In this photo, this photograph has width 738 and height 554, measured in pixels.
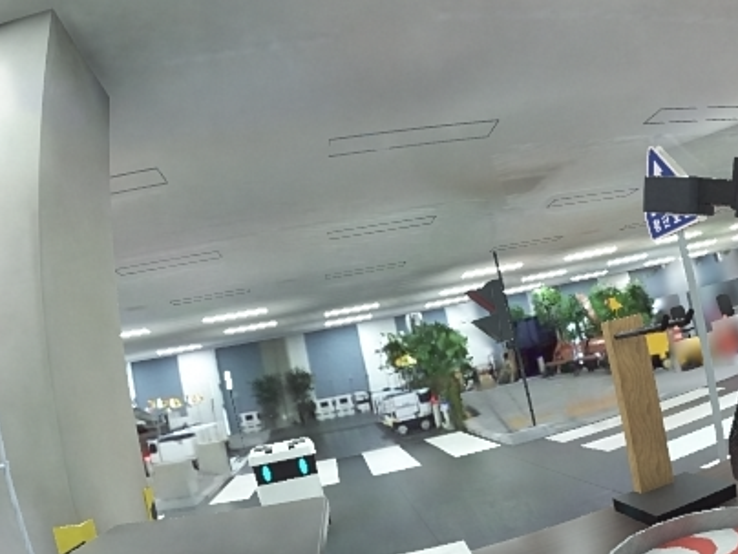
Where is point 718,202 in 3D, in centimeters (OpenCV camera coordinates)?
(24.3, -5.2, 34.3)

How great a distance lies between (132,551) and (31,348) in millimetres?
723

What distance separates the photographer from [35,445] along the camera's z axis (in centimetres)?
157.5

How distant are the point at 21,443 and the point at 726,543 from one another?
1901mm

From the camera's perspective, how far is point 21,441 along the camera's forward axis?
5.159ft

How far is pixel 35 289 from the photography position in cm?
166.7

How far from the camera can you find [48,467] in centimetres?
156.6

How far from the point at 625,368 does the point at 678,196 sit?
0.21m

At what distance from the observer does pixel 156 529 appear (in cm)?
163.1

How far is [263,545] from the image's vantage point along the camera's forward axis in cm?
129.9

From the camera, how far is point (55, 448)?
1.58m

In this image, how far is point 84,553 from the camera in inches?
54.23

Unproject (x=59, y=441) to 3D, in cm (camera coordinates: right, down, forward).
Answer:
(-99.3, 51.7, 158.6)

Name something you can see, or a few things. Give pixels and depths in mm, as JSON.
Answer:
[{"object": "wooden stand", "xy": [647, 434], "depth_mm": 504}]
